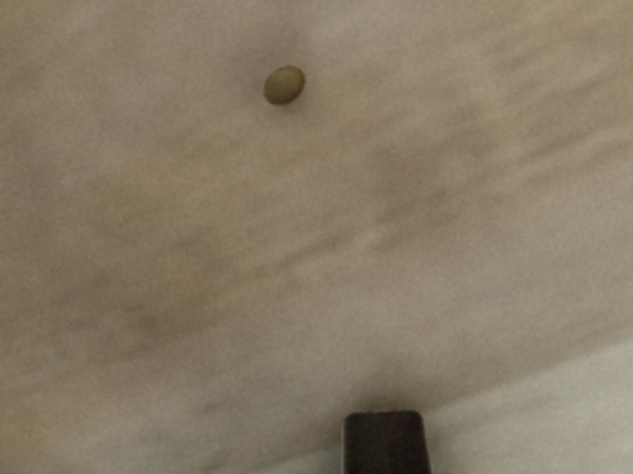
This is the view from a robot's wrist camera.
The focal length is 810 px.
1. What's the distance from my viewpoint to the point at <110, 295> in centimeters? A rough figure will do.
12 cm
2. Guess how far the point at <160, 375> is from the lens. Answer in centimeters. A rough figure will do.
12 cm
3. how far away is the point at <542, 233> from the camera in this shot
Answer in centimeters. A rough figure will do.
10 cm
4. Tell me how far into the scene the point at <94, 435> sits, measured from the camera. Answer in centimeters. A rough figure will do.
13 cm
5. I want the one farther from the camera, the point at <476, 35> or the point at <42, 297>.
The point at <42, 297>
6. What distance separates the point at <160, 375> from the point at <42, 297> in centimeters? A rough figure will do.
2 cm
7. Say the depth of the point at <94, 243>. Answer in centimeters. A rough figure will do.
11 cm
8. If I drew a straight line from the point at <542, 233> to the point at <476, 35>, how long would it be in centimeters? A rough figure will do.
3 cm
